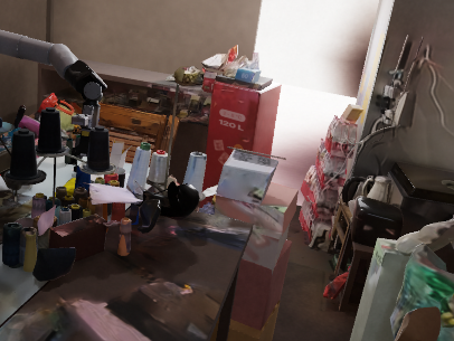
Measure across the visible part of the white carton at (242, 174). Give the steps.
Physical size ~ 19.0 cm
Edge pixels: (222, 170), (270, 181)
Size in the image = sqrt((270 - 222)**2 + (181 - 170)**2) = 49 px
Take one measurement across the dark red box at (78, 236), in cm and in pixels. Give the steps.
Physical size ~ 11.4 cm
Edge pixels: (73, 220), (86, 258)
Size in the image = sqrt((86 - 73)**2 + (258 - 220)**2) = 40 px
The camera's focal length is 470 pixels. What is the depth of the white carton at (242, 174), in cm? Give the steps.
Depth = focal length * physical size / size in the image = 470 * 19.0 / 49 = 182.2 cm
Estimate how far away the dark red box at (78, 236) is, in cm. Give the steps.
Depth = focal length * physical size / size in the image = 470 * 11.4 / 40 = 133.9 cm
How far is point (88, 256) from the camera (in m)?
1.362
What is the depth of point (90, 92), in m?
1.569
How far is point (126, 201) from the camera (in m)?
1.408
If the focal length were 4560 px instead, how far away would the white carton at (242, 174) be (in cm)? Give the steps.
Depth = focal length * physical size / size in the image = 4560 * 19.0 / 49 = 1768.2 cm
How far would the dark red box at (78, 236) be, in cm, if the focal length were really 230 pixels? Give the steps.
Depth = focal length * physical size / size in the image = 230 * 11.4 / 40 = 65.5 cm
